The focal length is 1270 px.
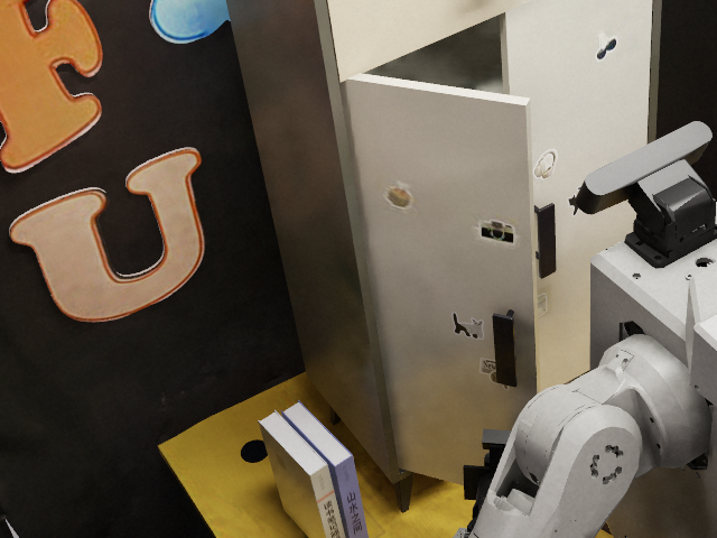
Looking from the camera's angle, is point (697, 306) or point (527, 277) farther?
point (527, 277)

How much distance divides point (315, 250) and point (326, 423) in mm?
567

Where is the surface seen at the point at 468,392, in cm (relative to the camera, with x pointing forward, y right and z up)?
(197.5, 17.1, -19.2)

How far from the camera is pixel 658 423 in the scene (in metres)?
1.381

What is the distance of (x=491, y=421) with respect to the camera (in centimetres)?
200.0

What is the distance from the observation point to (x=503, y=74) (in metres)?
1.808

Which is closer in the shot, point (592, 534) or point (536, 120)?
point (592, 534)

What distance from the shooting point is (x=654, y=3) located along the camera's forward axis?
186.8 cm

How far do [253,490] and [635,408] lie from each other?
3.671ft

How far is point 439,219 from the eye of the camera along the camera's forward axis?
1.750 m

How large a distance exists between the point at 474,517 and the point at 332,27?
0.754m

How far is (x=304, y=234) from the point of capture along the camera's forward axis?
6.634 feet

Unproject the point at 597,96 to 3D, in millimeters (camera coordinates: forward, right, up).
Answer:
(1916, 360, 259)

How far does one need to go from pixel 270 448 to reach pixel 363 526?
21.0 centimetres

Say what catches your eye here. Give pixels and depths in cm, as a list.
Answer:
- white book (310,510): 216.0 cm

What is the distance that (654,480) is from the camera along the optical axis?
1.566m

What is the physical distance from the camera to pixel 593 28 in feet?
6.008

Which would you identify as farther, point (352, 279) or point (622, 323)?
point (352, 279)
